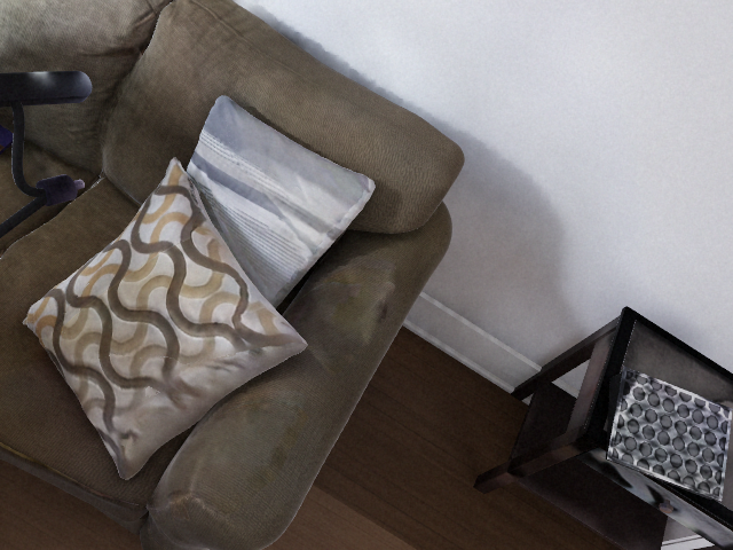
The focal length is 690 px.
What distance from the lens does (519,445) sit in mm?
2001

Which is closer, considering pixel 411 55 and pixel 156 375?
pixel 156 375

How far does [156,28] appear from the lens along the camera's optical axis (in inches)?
56.34

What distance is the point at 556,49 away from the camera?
53.02 inches

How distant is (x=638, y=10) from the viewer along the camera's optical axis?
1223 mm

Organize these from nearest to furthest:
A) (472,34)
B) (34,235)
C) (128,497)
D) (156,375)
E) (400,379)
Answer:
(156,375), (128,497), (472,34), (34,235), (400,379)

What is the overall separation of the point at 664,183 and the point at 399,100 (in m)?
0.615

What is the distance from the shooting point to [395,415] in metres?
2.096

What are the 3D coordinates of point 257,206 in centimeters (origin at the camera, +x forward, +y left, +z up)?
(138.2, 21.9, 13.6)

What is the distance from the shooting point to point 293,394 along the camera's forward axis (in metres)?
1.244

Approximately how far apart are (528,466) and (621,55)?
3.461 feet

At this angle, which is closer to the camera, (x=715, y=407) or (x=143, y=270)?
(x=143, y=270)

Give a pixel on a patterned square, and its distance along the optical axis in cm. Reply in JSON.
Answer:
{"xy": [643, 425], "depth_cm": 156.2}

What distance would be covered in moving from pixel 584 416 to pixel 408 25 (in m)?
0.994

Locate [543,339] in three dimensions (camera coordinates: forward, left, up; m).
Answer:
(2.030, -0.520, -0.190)

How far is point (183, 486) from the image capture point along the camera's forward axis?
1163mm

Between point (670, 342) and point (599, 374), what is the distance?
0.694 ft

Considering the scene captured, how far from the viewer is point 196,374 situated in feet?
3.989
